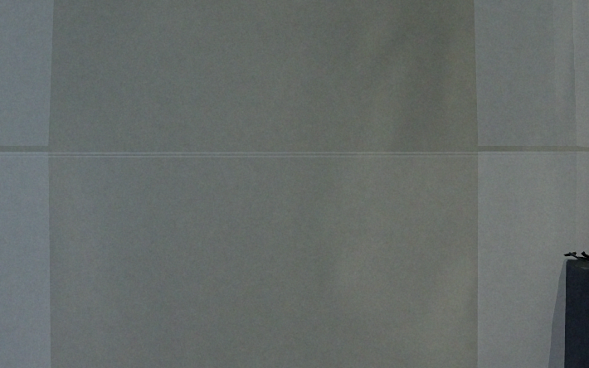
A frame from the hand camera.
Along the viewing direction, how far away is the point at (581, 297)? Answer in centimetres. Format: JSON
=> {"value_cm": 7.6}
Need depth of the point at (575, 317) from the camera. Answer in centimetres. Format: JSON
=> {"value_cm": 7.8}
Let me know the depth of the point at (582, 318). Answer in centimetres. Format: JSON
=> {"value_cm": 7.6}
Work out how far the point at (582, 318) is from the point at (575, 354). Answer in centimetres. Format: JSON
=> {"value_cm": 0.4}
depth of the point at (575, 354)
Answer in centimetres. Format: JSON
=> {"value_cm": 7.8}
